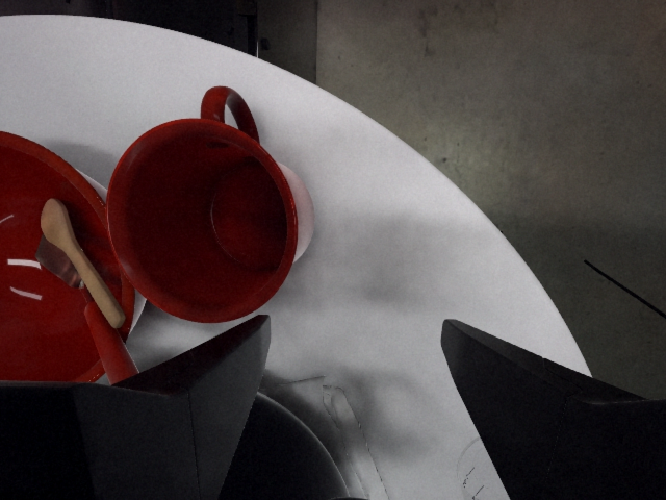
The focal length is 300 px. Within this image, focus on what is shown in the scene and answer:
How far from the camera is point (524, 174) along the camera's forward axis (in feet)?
2.713

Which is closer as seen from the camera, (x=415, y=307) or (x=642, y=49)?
(x=415, y=307)

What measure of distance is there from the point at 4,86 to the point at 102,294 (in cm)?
17.8

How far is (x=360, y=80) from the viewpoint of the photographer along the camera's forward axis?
2.739 ft

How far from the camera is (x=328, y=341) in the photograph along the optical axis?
222 mm

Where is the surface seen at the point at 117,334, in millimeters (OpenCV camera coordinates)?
(-120, 47, 169)

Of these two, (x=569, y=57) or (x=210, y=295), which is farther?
(x=569, y=57)

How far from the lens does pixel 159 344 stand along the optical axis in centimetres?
23.8

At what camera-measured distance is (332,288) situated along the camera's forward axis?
0.215 m

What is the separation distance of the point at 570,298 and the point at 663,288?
24.3 centimetres

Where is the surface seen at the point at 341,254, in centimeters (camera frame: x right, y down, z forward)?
(0.6, 0.3, 21.1)

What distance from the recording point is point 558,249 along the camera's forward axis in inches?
33.44

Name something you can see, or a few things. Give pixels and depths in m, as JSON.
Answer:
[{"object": "small wooden spoon", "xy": [66, 241], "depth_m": 0.197}, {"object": "red mug", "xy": [213, 213], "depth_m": 0.214}]

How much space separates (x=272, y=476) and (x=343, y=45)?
37.63 inches

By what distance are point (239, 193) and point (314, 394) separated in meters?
0.157

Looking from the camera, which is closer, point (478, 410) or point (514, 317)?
point (478, 410)

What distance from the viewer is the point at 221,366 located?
6.9 centimetres

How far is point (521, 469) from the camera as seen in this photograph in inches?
2.67
